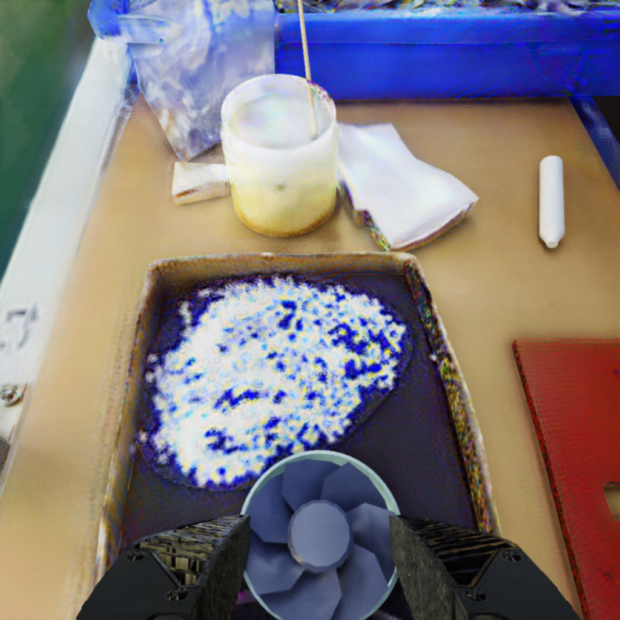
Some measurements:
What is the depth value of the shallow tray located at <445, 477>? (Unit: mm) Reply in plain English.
About 221 millimeters.

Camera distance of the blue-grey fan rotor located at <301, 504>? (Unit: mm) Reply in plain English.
It's roughly 181 millimeters from the lens.

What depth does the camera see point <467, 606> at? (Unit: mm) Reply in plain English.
Estimated at 103 millimeters.

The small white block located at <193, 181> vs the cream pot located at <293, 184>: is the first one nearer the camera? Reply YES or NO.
NO

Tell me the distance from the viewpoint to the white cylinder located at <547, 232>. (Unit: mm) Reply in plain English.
I'd estimate 310 millimeters.

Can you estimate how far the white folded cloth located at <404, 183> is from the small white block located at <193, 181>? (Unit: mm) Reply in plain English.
Approximately 146 millimeters.

